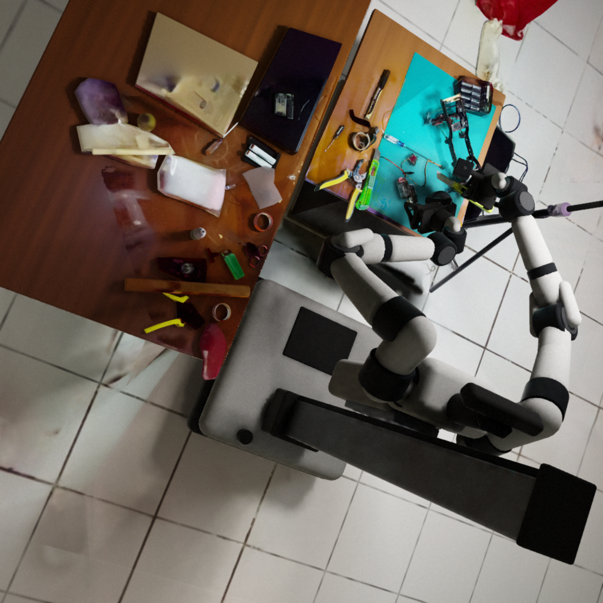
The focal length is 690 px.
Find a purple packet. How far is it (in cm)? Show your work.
Pixel: (90, 94)
Edges: (91, 78), (108, 124)
Size in the image = sqrt((108 - 91)**2 + (124 - 78)**2) = 49 px
Real size ~ 10.6 cm
Distance = focal length * real size / size in the image = 690 * 10.6 / 49 = 149.3 cm
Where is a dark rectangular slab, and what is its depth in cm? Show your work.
Pixel: (292, 75)
Edges: (266, 141), (310, 34)
Size in the image = sqrt((310 - 266)**2 + (141 - 34)**2) = 116 px
Real size ~ 30.1 cm
Distance = focal length * real size / size in the image = 690 * 30.1 / 116 = 179.0 cm
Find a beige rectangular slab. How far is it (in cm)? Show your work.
Pixel: (179, 83)
Edges: (144, 52), (240, 100)
Size in the image = sqrt((240 - 144)**2 + (100 - 52)**2) = 107 px
Real size ~ 24.4 cm
Distance = focal length * real size / size in the image = 690 * 24.4 / 107 = 157.3 cm
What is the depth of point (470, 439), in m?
1.455
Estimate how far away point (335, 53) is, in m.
1.772
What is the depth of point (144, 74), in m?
1.588
